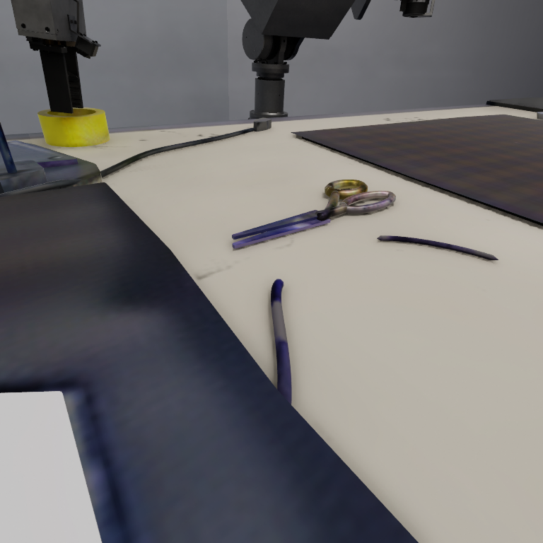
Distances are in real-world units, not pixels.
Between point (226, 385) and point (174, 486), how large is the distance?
0.154ft

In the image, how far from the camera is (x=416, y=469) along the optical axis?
155 mm

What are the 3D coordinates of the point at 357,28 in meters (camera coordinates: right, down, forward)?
(0.483, -1.364, 1.987)

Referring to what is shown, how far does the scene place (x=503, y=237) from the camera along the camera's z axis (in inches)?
14.16

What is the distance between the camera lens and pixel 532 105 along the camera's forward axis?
4.133 feet

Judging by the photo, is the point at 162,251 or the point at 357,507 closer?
the point at 357,507

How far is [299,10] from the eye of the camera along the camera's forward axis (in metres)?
0.963

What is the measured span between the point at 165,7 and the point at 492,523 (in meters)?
1.838

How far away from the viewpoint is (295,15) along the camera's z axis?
3.193ft

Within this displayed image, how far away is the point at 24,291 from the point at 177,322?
0.101 meters

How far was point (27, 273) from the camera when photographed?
0.234m

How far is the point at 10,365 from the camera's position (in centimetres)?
16.8

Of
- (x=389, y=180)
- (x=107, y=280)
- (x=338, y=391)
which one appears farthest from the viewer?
(x=389, y=180)

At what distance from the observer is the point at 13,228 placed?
0.938ft

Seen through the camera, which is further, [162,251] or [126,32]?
[126,32]

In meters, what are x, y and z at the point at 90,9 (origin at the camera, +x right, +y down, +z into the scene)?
(-0.676, -0.980, 1.323)

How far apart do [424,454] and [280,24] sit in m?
1.115
